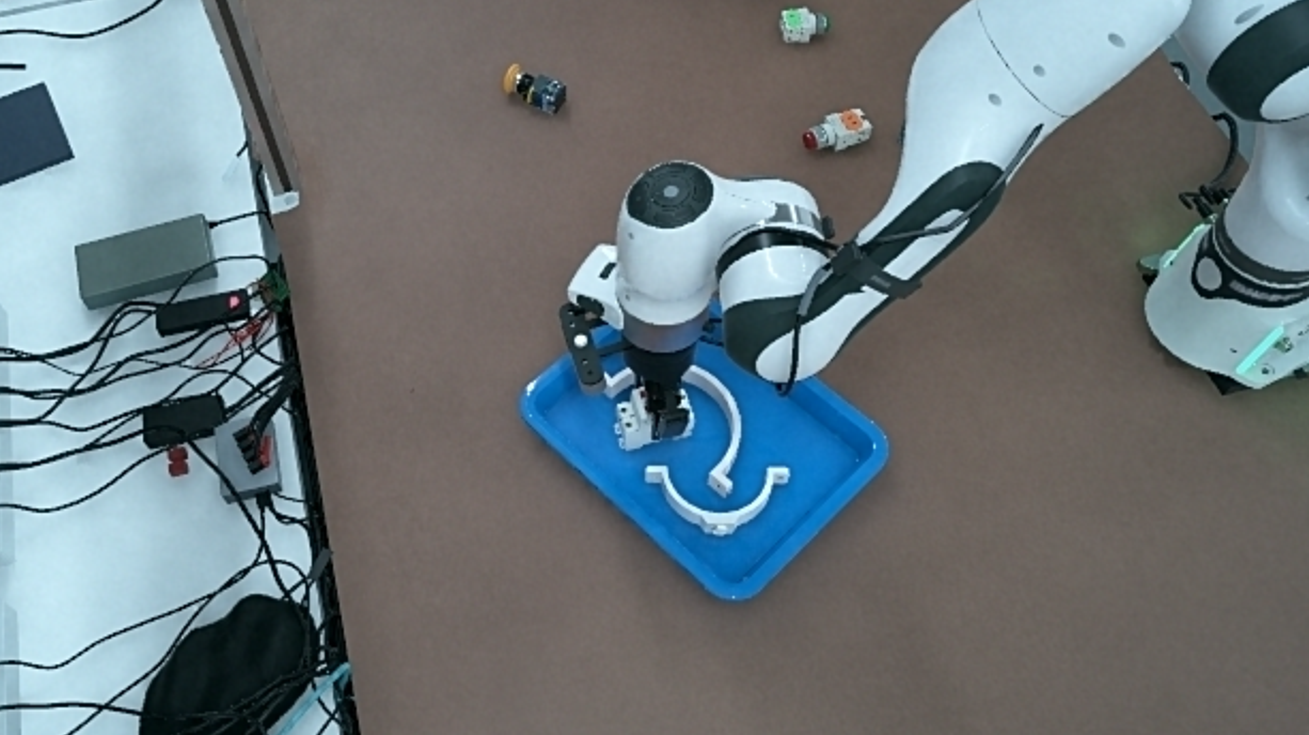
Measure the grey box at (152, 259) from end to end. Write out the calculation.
Actual size ≈ 16.2 cm
Edge pixels: (79, 279), (213, 244)
Apparent size = √((213 − 79)² + (279 − 244)²) = 138 px
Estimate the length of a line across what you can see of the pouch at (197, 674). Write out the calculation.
Actual size ≈ 16.5 cm
Edge pixels: (143, 705), (296, 619)
Apparent size = √((296 − 143)² + (705 − 619)²) = 176 px
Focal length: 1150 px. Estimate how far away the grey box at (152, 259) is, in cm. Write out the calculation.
Depth = focal length × actual size / apparent size = 1150 × 16.2 / 138 = 135.0 cm
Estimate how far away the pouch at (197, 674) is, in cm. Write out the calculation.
Depth = focal length × actual size / apparent size = 1150 × 16.5 / 176 = 107.8 cm
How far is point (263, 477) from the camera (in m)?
1.239
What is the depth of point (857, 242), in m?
0.867
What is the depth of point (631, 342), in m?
1.076
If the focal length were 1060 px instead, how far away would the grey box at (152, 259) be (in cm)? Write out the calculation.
Depth = focal length × actual size / apparent size = 1060 × 16.2 / 138 = 124.4 cm
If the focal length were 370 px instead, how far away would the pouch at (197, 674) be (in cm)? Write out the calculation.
Depth = focal length × actual size / apparent size = 370 × 16.5 / 176 = 34.7 cm
